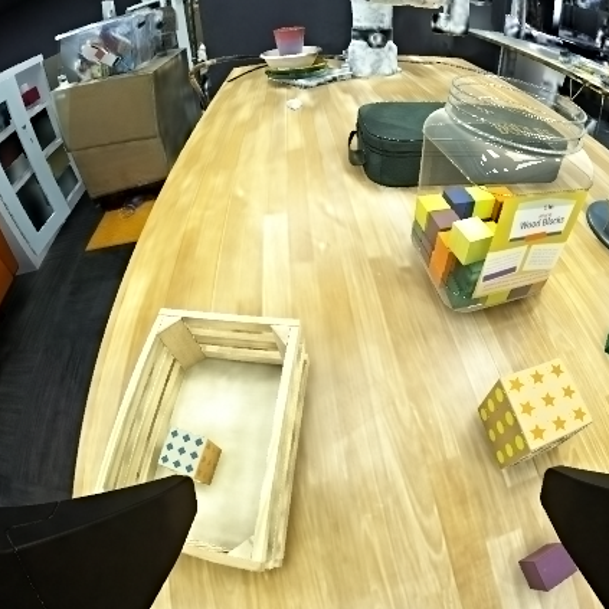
Along the approach direction, how far is the wooden crate at (262, 441) past the fingertips (cm)? Use a full sentence.
The forward distance from the fingertips along the gripper's axis to the wooden crate at (262, 441) is 16.0cm.
Work out how the tool tip must move in its own frame to touch the small purple cube at (552, 563). [cm] Use a full sentence.
To bring the fingertips to the small purple cube at (552, 563), the gripper must move 11.8cm right, 11.8cm down and 7.5cm forward.
Tell me whether the jaws would still fall short of the small patterned cube at (196, 457) once pushed 20cm along their axis. (yes/no)
No.
